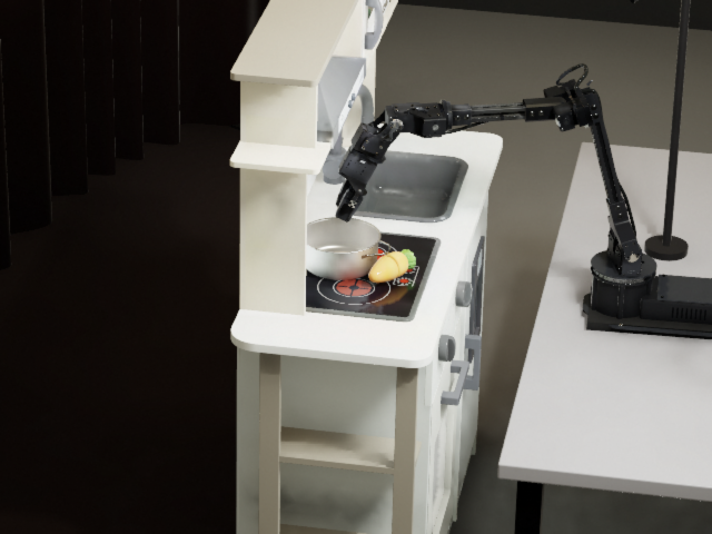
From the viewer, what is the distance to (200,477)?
4.725 metres

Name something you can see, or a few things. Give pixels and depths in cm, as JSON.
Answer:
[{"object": "oven knob", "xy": [461, 293], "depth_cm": 426.9}, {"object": "toy carrot", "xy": [378, 275], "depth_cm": 413.4}]

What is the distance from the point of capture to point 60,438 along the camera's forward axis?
483.0 centimetres

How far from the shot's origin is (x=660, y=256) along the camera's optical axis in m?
4.520

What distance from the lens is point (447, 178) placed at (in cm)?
457.0

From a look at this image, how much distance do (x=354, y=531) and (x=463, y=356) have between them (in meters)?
0.364

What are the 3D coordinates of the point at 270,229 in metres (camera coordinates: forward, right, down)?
(4.022, -0.121, -0.053)

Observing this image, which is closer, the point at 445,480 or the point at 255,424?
the point at 255,424

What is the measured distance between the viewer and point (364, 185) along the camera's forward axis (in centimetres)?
418.8

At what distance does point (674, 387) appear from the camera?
4150 mm

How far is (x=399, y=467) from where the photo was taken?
4.061 meters

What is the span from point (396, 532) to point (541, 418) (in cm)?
27.1

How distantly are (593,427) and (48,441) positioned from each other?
116.6 centimetres

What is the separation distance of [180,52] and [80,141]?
398 millimetres

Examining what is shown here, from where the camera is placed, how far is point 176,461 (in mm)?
4772

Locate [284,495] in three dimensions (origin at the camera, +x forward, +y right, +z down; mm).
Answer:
(4217, -107, 340)

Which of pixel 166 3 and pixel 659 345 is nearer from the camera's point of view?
pixel 659 345

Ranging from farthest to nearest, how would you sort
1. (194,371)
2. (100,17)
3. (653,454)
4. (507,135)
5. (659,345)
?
(507,135)
(100,17)
(194,371)
(659,345)
(653,454)
